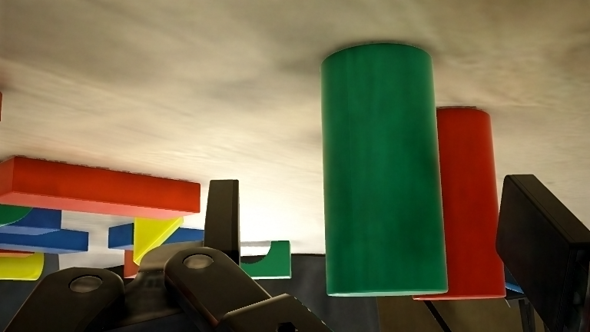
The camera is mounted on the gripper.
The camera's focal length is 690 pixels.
The camera depth at the red plank block at (117, 190) is 30 centimetres.
The estimated depth of pixel (445, 282) from the camera is 16 centimetres.
From where the picture was taken, the green arch block at (270, 266) is about 57 centimetres away.
The estimated depth of pixel (549, 163) from the camera is 31 centimetres.
